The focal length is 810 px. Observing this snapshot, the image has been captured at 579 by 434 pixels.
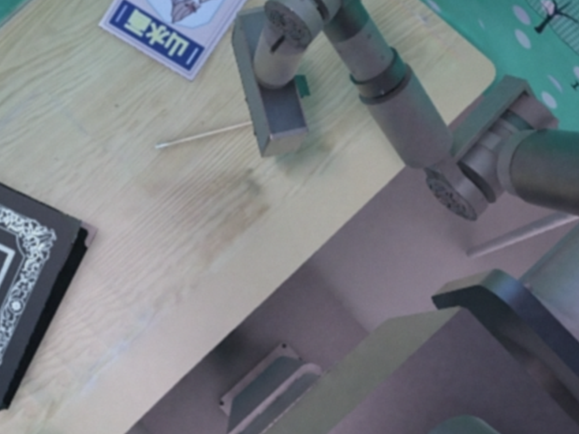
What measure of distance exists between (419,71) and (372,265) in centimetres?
76.5

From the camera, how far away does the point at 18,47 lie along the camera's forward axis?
108.6 centimetres

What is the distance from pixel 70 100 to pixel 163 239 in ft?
0.750

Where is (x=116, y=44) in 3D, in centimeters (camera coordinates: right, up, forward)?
(-23.6, 23.5, 109.5)

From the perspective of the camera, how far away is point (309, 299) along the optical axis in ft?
5.749

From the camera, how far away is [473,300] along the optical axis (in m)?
0.549

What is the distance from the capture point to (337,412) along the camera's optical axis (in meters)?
0.490

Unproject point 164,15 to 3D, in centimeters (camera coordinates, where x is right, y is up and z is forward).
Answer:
(-17.1, 27.4, 110.0)

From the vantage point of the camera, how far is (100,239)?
1052 mm

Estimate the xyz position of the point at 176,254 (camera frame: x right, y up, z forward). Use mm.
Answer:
(-149, -49, 1055)

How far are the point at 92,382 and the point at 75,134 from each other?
0.330m

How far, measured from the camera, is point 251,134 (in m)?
1.086

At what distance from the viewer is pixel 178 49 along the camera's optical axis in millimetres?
1094

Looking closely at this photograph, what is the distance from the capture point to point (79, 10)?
1.099 m

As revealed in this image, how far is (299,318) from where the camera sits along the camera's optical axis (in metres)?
1.745
